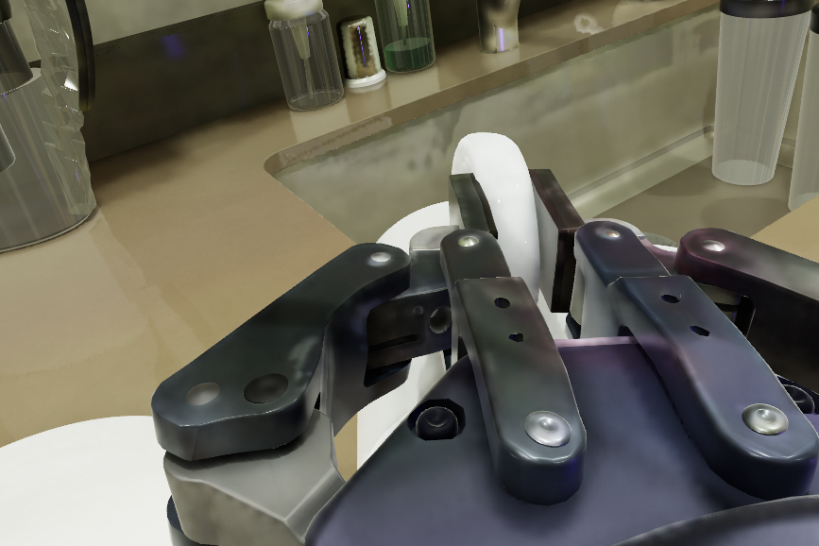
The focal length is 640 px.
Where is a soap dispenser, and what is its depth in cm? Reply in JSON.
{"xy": [298, 26], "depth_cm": 64.8}
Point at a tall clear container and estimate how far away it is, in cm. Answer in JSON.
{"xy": [758, 92], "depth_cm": 77.2}
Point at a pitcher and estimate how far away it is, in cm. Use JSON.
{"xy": [12, 113], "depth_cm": 47.5}
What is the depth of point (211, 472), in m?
0.09
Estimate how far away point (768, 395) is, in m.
0.08
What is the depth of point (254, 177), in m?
0.57
